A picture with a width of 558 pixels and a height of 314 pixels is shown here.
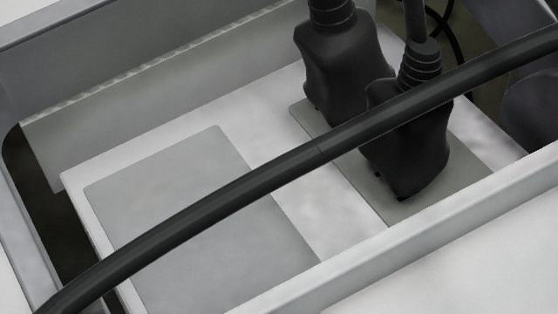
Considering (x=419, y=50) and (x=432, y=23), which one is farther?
(x=432, y=23)

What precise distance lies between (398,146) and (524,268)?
0.173 ft

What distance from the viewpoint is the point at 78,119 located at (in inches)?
13.12

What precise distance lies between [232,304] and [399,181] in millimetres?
56

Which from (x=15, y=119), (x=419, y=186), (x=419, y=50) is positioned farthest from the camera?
(x=15, y=119)

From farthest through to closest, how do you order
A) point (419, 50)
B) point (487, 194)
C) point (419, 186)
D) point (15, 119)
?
point (15, 119) → point (419, 186) → point (419, 50) → point (487, 194)

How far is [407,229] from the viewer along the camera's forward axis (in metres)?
0.245

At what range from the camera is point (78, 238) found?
1.098 m

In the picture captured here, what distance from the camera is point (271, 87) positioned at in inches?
13.93

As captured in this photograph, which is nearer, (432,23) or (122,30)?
(122,30)

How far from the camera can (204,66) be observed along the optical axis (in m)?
0.345

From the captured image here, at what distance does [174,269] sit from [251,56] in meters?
0.085

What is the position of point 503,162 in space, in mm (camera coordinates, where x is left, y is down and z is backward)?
(-64, 2, -306)

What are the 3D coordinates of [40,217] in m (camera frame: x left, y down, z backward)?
(0.248, 0.063, -1.114)

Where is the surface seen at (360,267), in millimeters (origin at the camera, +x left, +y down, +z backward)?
(-18, 25, -242)

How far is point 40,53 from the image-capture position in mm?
304

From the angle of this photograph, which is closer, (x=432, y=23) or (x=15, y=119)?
(x=15, y=119)

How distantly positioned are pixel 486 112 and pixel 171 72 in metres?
0.847

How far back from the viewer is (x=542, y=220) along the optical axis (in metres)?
0.256

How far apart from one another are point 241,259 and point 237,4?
3.23 inches

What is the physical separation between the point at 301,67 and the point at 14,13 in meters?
0.100

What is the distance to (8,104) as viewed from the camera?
0.313m

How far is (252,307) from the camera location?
237 millimetres
